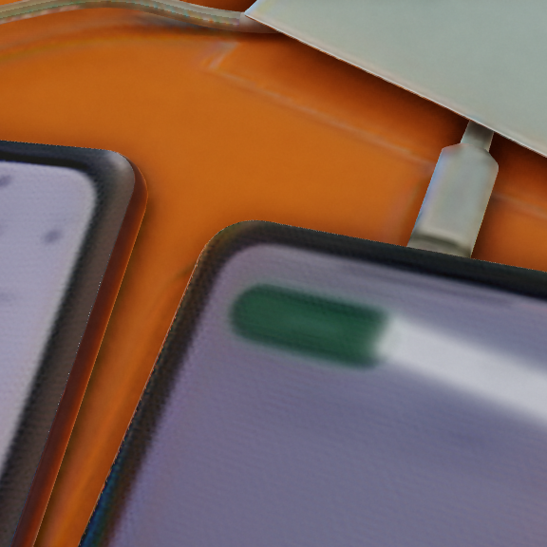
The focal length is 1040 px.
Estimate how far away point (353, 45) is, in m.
0.203
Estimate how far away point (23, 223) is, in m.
0.193
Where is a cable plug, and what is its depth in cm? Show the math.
Position in the image: (462, 163)
Endpoints: (430, 180), (489, 200)
Span in the image = √((489 − 430)² + (200 − 180)²) = 62 px
Real span ≈ 1.1 cm
Distance from the camera = focal length × real span ÷ span in the image = 1040 × 1.1 ÷ 62 = 18.5 cm
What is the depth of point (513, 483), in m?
0.156
